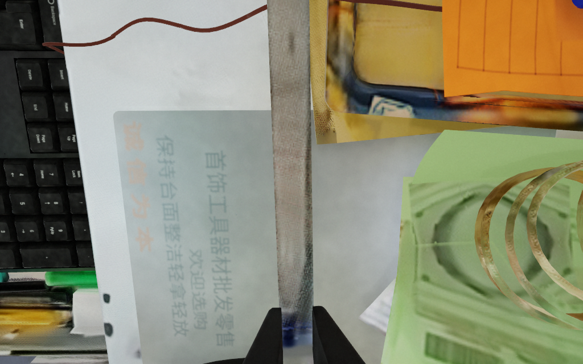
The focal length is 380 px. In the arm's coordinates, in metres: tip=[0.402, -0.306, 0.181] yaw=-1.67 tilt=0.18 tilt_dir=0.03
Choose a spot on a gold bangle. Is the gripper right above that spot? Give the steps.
Gold bangle: pixel (514, 265)
Going straight down, the gripper lands at: (292, 214)
Error right in the picture ≈ 0.088 m
Error up in the picture ≈ -0.005 m
Picture right, in the arm's axes = (cos(yaw), sin(yaw)) = (cos(-1.67), sin(-1.67)) = (-0.099, -0.995)
Picture up, in the arm's axes = (-sin(yaw), cos(yaw)) = (0.995, -0.099)
Move = error right × picture right + error up × picture up = 0.088 × (-0.099, -0.995) + (-0.005) × (0.995, -0.099) = (-0.014, -0.087) m
New position = tip + move = (0.402, -0.306) + (-0.014, -0.087) = (0.388, -0.393) m
Length of the move = √((-0.014)² + (-0.087)²) = 0.088 m
Lined up (within 0.02 m)? 0.088 ≥ 0.02, so no
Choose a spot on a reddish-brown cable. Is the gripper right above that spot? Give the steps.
Reddish-brown cable: pixel (264, 8)
Going straight down, the gripper lands at: (292, 214)
Error right in the picture ≈ -0.008 m
Error up in the picture ≈ 0.092 m
Picture right, in the arm's axes = (cos(yaw), sin(yaw)) = (cos(-1.67), sin(-1.67)) = (-0.099, -0.995)
Picture up, in the arm's axes = (-sin(yaw), cos(yaw)) = (0.995, -0.099)
Move = error right × picture right + error up × picture up = -0.008 × (-0.099, -0.995) + 0.092 × (0.995, -0.099) = (0.092, -0.001) m
New position = tip + move = (0.402, -0.306) + (0.092, -0.001) = (0.494, -0.307) m
Length of the move = √(0.092² + (-0.001)²) = 0.092 m
Lined up (within 0.02 m)? 0.092 ≥ 0.02, so no
